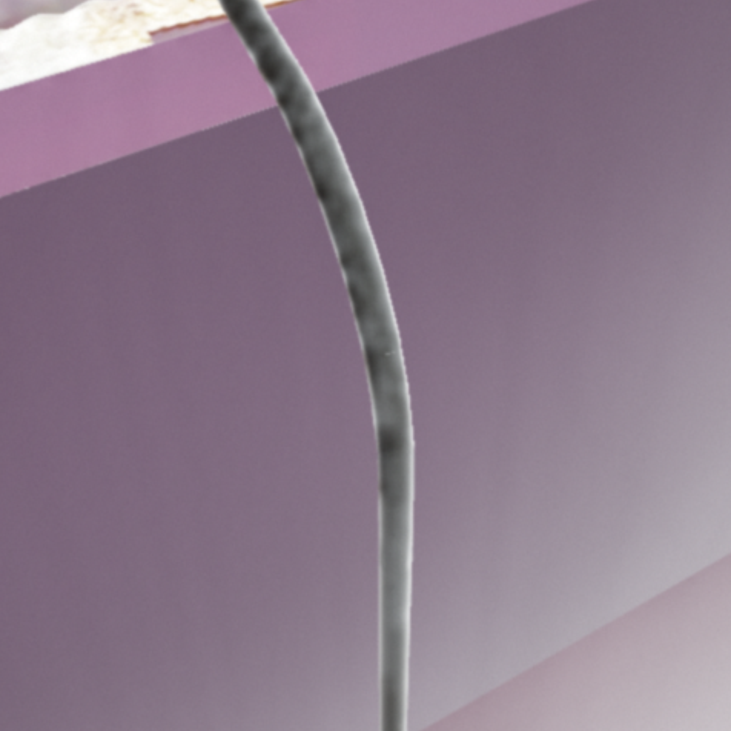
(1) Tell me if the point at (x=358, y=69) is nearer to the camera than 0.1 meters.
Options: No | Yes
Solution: No
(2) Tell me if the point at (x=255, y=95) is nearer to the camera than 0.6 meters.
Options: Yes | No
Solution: Yes
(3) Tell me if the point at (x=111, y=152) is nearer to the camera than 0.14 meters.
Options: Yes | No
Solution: No
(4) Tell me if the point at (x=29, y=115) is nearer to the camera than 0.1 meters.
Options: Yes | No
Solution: No
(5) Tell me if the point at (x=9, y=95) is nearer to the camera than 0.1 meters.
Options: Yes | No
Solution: No
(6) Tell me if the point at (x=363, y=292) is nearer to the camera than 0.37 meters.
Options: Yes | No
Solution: Yes
